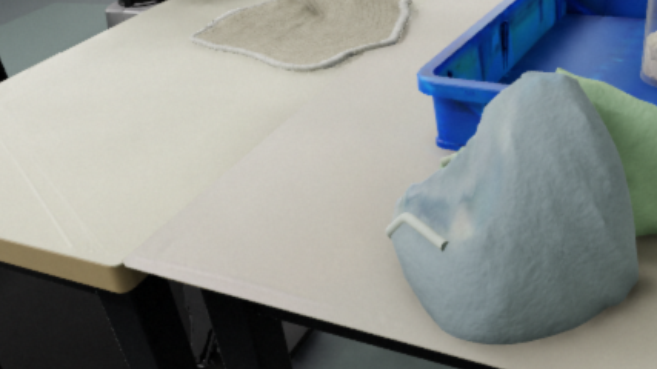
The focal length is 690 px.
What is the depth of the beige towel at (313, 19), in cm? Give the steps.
True size ~ 25.7 cm
Opposite edges: (210, 22), (410, 18)
Size in the image = sqrt((410 - 210)**2 + (22 - 18)**2) = 200 px
Distance = focal length * true size / size in the image = 690 * 25.7 / 200 = 88.7 cm
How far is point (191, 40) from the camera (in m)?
0.854
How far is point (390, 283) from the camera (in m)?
0.429
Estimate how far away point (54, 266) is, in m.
0.513
